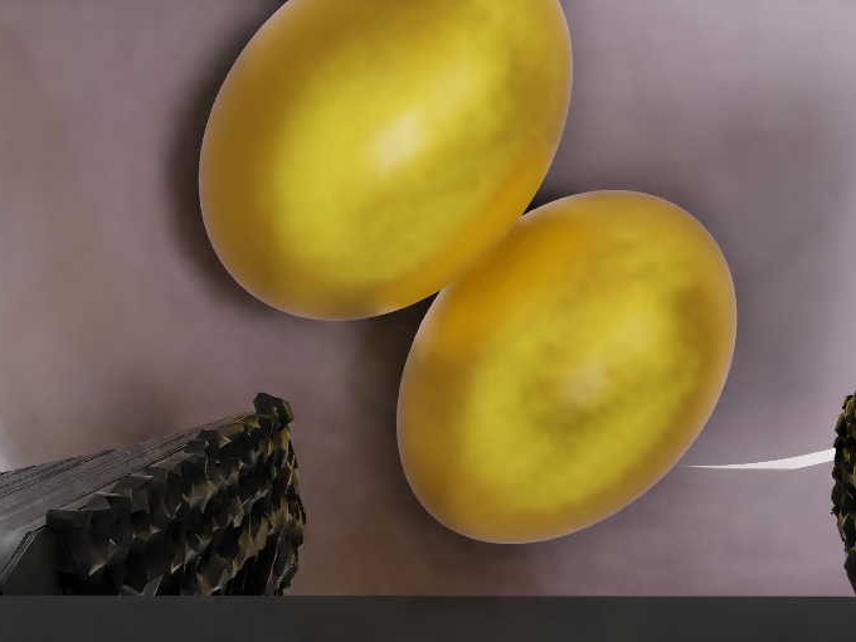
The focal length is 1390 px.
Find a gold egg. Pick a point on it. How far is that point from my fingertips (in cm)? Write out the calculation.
Where the fingertips would meet: at (569, 458), depth ≈ 16.1 cm
Gold egg: at (543, 383), depth ≈ 18.9 cm
Ahead = object depth - fingertip depth = 18.9 - 16.1 = 2.8 cm
Right of the fingertips ≈ -0.3 cm
Down from the fingertips ≈ -0.8 cm
Total distance = sqrt(ahead^2 + right^2 + down^2) = sqrt(2.8^2 + (-0.3)^2 + (-0.8)^2) = 2.9 cm
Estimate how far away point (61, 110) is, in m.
0.185
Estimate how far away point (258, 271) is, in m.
0.187
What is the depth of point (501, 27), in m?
0.175
